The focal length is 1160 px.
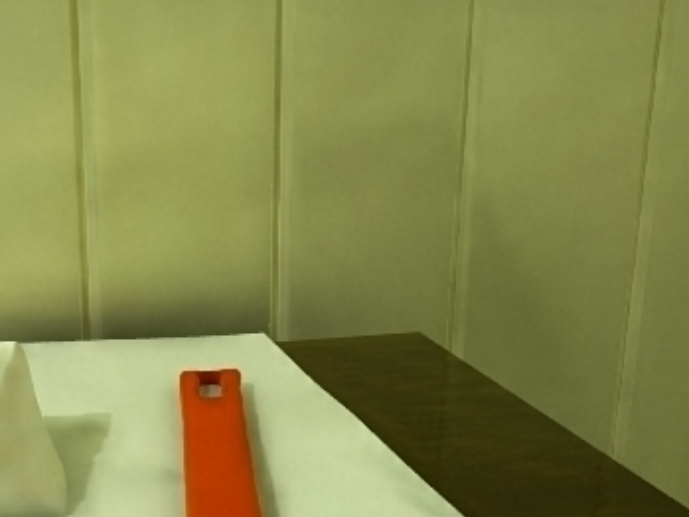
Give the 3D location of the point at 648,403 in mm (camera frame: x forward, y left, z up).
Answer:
(585, -145, -72)

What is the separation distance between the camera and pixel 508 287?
1.789 ft

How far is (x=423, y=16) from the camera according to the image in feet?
1.66

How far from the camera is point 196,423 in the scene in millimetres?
355

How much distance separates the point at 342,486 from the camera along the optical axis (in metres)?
0.33

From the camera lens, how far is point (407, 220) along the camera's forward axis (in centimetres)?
52.1

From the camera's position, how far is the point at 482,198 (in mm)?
532

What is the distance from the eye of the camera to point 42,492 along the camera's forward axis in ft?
0.97

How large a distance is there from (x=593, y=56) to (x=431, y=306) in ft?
0.41

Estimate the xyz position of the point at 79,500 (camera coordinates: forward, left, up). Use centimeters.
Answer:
(31.4, 7.4, -6.8)

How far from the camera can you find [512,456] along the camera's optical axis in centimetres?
36.6

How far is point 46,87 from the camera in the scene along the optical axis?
45.5 cm

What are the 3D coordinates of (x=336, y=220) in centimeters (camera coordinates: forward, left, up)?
(50.9, 0.4, 1.6)
